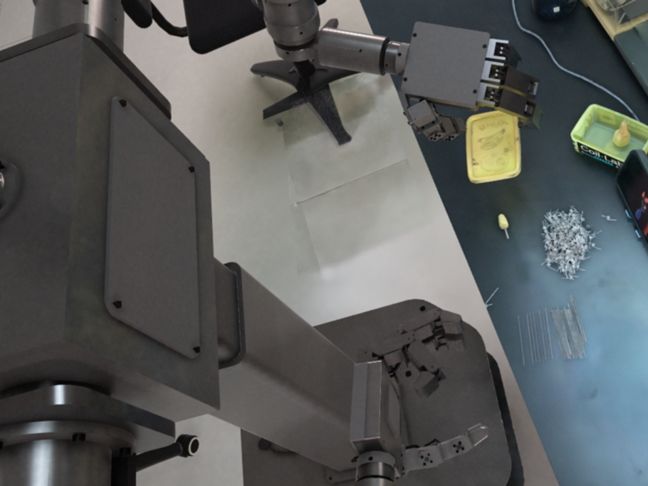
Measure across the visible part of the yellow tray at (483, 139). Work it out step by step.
True span ≈ 7.8 cm
Edge pixels: (466, 148), (520, 144)
Apparent span = √((520 - 466)² + (148 - 144)²) = 54 px
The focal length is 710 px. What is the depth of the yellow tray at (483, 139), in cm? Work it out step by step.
Depth = focal length × true span / apparent span = 710 × 7.8 / 54 = 102.6 cm
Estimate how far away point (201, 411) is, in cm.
70.9
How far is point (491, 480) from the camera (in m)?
1.334
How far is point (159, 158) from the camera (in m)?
0.731
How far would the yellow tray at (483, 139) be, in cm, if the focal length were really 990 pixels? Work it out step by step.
Depth = focal length × true span / apparent span = 990 × 7.8 / 54 = 143.0 cm
